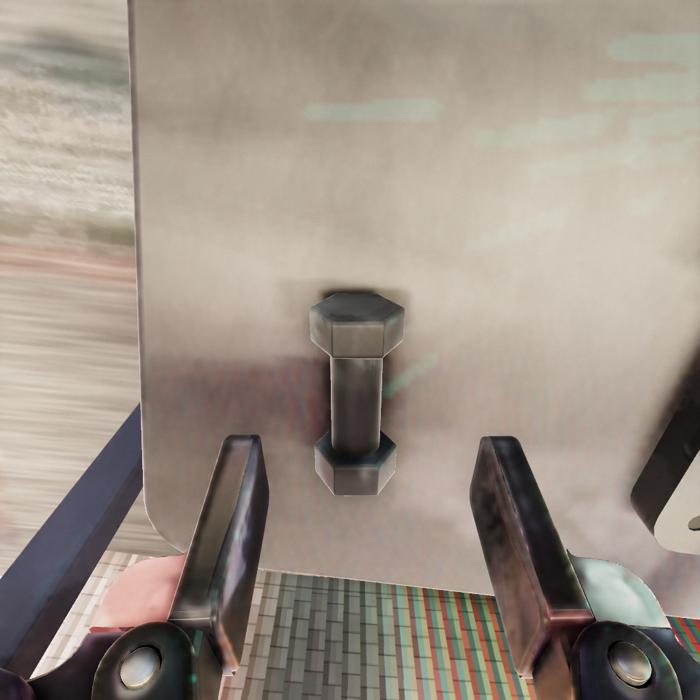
[request] Is the spot at (200, 333) on the gripper's right or left side?
A: right B: left
[reply] B
[request] Would moving the gripper 3 centimeters in its pointing direction leave it still before the bolt at (368, 319)?
A: Yes B: No
[reply] B
[request] Is the spot at (141, 443) or the spot at (146, 286) nearer my end effector?
A: the spot at (146, 286) B: the spot at (141, 443)
[reply] A
[request] If I'm looking through this camera, how far away is the spot at (200, 333)?
A: 12.1 centimeters B: 8.3 centimeters
[reply] A
